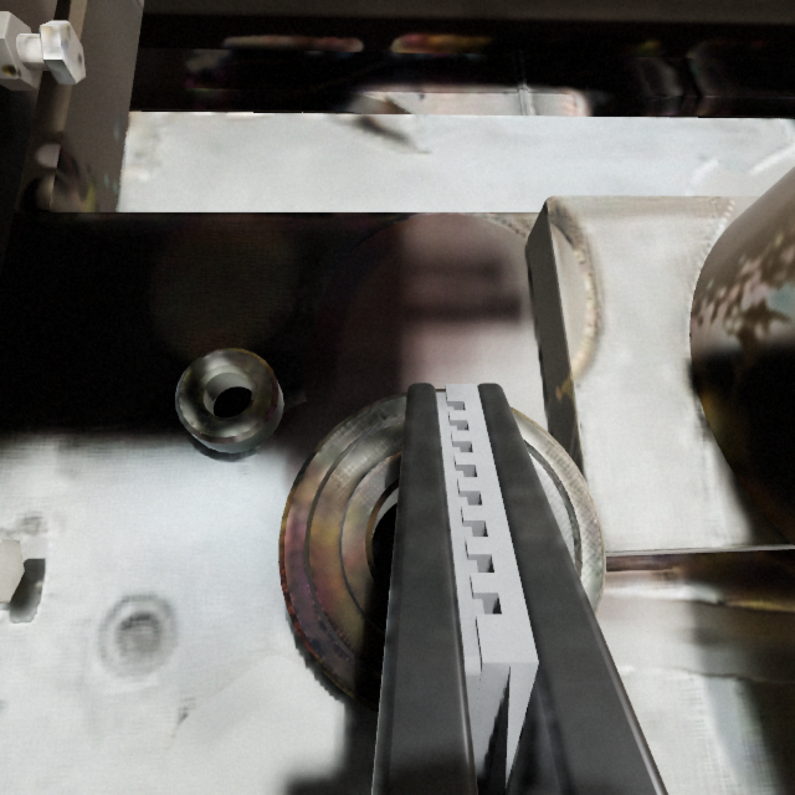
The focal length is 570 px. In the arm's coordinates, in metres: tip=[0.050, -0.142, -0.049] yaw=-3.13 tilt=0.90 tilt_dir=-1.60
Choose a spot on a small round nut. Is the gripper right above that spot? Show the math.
Small round nut: at (232, 368)
Where the gripper would land: (426, 495)
Gap right in the picture: about -0.037 m
Gap up in the picture: about 0.021 m
Picture right, in the arm's axes = (cos(yaw), sin(yaw)) = (cos(-3.13), sin(-3.13)) = (-1.000, -0.012)
Picture up, in the arm's axes = (-sin(yaw), cos(yaw)) = (0.012, -1.000)
Move = gap right * picture right + gap up * picture up = -0.037 * (-1.000, -0.012) + 0.021 * (0.012, -1.000) = (0.037, -0.021) m
Goal = tip + move = (0.050, -0.142) + (0.037, -0.021) = (0.087, -0.163) m
Length of the move = sqrt(0.037^2 + (-0.021)^2) = 0.043 m
Lined up (within 0.02 m)? 0.043 >= 0.02, so no
